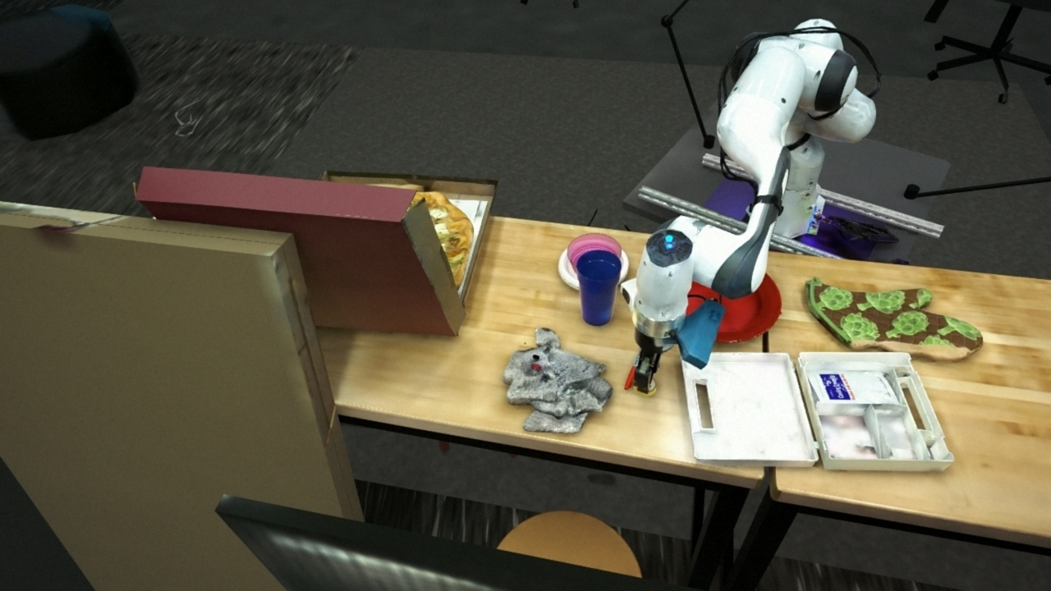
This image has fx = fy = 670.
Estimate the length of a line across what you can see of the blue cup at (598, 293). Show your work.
True span ≈ 16.3 cm
Edge pixels: (598, 249), (598, 325)
Span in the image = 325 - 249 = 76 px
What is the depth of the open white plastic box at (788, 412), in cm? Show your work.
True span ≈ 43.2 cm
Edge pixels: (688, 412), (934, 412)
Span in the image = 934 - 688 = 246 px
Depth = focal length · true span / span in the image = 670 · 43.2 / 246 = 117.7 cm
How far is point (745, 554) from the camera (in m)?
1.386
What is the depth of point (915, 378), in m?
1.227
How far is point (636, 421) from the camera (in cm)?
123.7
